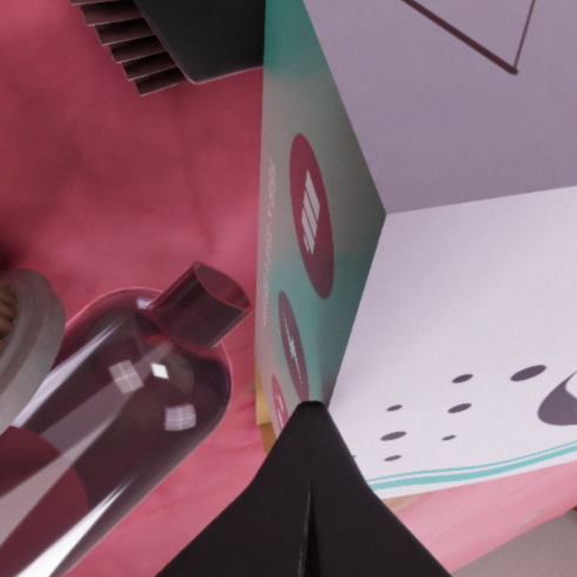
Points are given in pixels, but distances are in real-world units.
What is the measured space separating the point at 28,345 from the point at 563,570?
1.059 metres

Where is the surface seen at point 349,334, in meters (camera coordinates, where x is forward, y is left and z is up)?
(0.085, -0.008, -0.006)

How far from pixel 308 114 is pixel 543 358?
6.4 cm

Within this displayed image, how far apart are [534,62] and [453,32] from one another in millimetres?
11

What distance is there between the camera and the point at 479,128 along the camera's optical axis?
0.221ft

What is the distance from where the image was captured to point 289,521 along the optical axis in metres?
0.070

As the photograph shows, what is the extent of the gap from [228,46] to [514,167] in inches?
2.61

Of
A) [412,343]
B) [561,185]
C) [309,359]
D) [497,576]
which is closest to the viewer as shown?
[561,185]

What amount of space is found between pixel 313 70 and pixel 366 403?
6.1 centimetres

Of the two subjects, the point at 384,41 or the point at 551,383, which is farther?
the point at 551,383

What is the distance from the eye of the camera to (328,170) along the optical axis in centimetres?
8.0

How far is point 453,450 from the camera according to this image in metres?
0.159

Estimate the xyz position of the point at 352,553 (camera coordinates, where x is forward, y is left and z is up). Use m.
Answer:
(0.064, -0.007, -0.027)

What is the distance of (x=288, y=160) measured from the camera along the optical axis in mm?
104

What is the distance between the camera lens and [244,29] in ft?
0.358

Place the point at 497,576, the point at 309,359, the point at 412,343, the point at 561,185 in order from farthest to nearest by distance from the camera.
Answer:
the point at 497,576 → the point at 309,359 → the point at 412,343 → the point at 561,185

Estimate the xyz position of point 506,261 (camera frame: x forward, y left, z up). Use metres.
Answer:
(0.075, -0.027, 0.003)

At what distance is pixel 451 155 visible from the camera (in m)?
0.065

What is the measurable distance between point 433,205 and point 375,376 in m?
0.046

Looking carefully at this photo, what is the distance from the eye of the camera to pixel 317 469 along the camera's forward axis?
8.3 cm

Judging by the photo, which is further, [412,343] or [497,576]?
[497,576]

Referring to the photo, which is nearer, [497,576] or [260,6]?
[260,6]

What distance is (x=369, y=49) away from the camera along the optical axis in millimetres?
73
